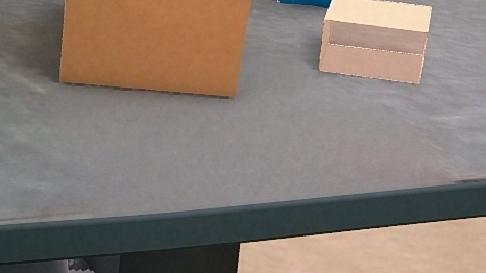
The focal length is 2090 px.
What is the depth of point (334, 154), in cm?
145.8
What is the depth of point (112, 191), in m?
1.341
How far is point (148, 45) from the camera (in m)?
1.540
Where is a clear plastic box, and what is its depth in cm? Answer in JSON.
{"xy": [360, 32], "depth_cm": 163.6}
